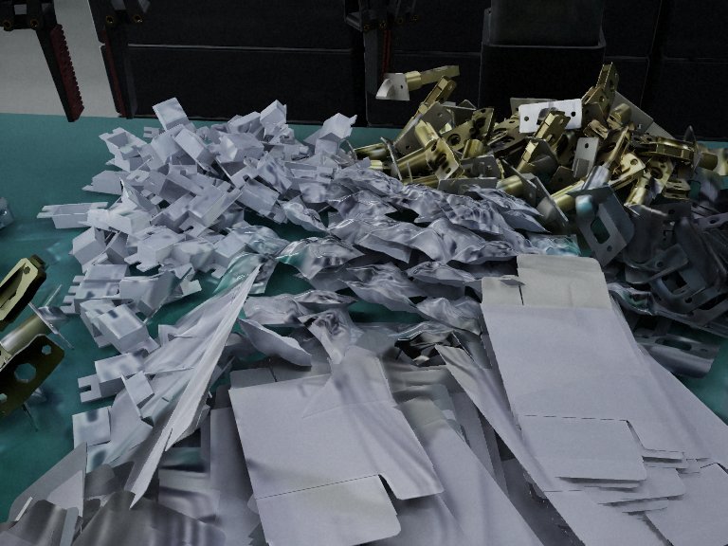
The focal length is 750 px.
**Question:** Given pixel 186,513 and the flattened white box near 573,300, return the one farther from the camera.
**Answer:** the flattened white box near 573,300

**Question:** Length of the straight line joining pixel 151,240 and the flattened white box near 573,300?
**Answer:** 35 cm

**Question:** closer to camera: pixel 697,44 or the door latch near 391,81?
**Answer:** the door latch near 391,81

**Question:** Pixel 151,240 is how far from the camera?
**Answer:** 64 cm

